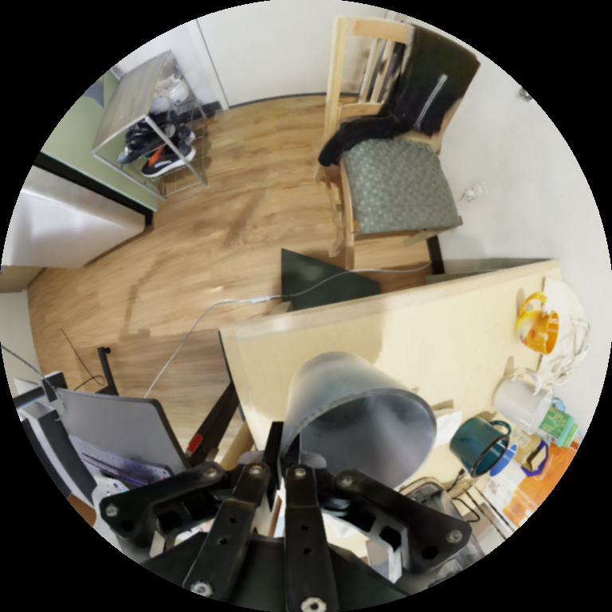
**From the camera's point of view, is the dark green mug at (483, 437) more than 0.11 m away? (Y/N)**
Y.

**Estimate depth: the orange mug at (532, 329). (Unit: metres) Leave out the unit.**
0.23

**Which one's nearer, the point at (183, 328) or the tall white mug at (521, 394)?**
tall white mug at (521, 394)

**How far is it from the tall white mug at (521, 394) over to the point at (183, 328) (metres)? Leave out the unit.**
1.34

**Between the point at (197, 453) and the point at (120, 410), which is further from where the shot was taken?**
point at (197, 453)

